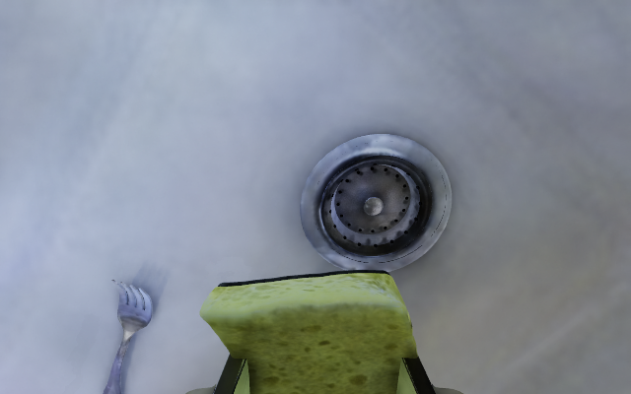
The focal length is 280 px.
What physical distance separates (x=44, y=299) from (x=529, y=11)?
1.225 feet

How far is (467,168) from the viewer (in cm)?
20.5

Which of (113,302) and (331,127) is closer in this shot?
(331,127)

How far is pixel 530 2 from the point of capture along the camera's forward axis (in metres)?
0.112

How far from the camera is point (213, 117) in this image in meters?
0.189

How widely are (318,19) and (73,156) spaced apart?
18.0cm

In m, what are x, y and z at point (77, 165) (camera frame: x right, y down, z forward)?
(-0.161, -0.021, 0.193)

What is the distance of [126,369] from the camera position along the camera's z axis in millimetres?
266

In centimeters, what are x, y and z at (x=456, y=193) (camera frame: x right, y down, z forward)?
(10.6, -0.3, 21.4)

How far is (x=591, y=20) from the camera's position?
0.337ft

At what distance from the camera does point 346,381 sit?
0.109m

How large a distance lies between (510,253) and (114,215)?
0.306 m

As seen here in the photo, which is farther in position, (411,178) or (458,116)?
(411,178)

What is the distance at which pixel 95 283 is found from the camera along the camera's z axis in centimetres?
23.3

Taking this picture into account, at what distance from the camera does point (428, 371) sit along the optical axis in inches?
10.58

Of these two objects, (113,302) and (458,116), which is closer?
(458,116)

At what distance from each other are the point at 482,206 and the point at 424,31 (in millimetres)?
130
